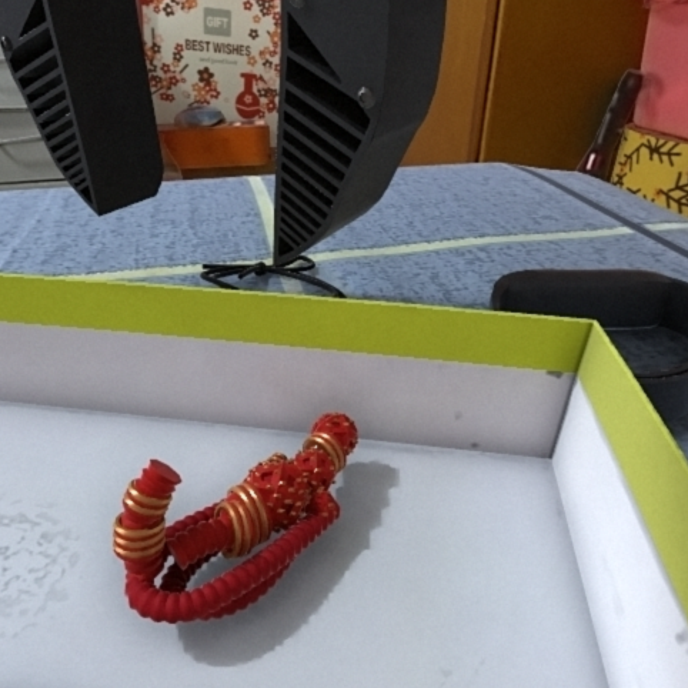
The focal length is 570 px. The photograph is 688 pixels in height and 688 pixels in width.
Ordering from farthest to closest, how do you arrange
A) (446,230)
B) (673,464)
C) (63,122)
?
(446,230) > (63,122) > (673,464)

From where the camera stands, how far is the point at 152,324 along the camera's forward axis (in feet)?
0.43

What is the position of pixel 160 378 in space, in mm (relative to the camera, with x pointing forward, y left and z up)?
(136, 44, -9)

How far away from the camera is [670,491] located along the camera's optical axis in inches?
3.19

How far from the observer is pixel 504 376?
12.3cm

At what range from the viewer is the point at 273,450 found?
0.426 feet

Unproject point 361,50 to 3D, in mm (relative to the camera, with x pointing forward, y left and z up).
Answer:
(104, -3, 53)

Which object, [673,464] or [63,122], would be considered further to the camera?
[63,122]

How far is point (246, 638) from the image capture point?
0.09 metres

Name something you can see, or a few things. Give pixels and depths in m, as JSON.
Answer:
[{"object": "black hair tie", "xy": [259, 267], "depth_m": 0.210}, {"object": "orange box", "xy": [249, 139], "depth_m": 1.484}, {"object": "red braided bracelet", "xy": [140, 528], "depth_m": 0.084}]

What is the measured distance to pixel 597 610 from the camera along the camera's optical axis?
0.309ft

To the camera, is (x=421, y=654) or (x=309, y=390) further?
(x=309, y=390)

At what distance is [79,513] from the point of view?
11.3 centimetres

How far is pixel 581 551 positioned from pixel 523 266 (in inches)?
5.57

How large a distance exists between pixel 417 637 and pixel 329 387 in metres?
0.06

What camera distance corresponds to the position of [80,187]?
0.16 meters

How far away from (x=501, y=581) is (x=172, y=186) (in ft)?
0.92

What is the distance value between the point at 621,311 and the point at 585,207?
132mm
